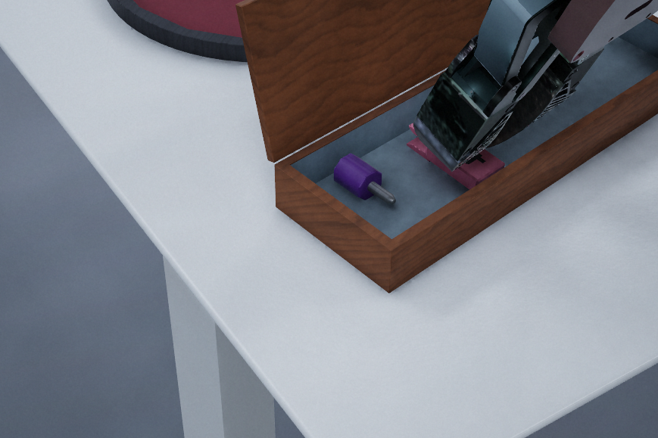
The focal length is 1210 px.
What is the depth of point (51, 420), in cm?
145.1
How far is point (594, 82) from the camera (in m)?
0.637
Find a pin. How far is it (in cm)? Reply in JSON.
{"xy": [364, 182], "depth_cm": 55.0}
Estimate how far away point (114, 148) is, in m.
0.592
